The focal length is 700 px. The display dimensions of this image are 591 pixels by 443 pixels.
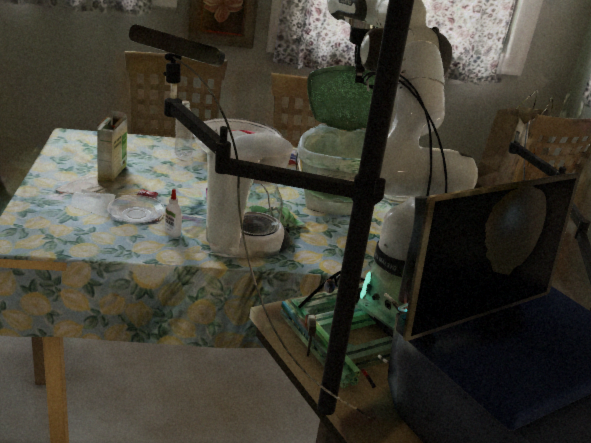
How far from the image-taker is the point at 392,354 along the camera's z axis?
1.380 metres

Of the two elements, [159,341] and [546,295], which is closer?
[546,295]

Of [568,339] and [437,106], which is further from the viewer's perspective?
[437,106]

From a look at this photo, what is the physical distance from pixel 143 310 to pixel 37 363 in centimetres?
72.9

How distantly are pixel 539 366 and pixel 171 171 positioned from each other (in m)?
1.522

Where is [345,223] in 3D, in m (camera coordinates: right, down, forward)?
(0.158, 0.006, 2.214)

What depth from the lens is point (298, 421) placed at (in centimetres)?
248.0

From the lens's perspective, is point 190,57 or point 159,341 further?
point 159,341

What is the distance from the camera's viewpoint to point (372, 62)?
1.625 meters

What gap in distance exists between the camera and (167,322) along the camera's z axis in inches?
77.43

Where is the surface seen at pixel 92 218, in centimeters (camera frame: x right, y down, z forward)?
(-59.8, -0.9, 205.7)

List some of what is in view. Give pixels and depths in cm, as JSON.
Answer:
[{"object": "chair", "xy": [543, 122], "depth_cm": 280.3}, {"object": "translucent container", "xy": [318, 150], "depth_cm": 230.5}, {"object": "cardboard snack box", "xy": [113, 128], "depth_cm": 219.2}, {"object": "black rectangular panel", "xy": [472, 272], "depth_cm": 122.8}]

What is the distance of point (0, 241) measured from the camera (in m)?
1.893

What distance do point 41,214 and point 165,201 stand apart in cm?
37.2

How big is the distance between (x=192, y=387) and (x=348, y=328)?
1.478 metres

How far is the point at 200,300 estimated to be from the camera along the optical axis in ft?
6.361

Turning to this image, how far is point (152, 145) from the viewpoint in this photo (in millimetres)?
2565

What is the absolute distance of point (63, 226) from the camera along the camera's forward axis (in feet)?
6.557
